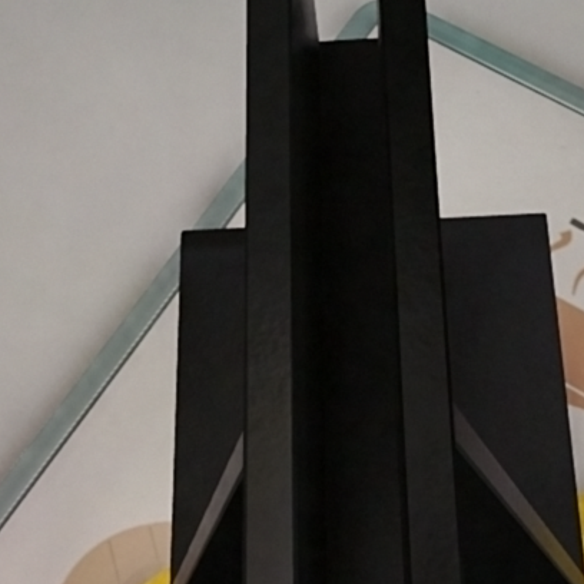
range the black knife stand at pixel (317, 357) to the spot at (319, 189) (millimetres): 35
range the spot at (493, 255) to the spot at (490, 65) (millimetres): 133
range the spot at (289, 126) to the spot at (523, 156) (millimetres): 236
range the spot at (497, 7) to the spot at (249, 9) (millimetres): 269
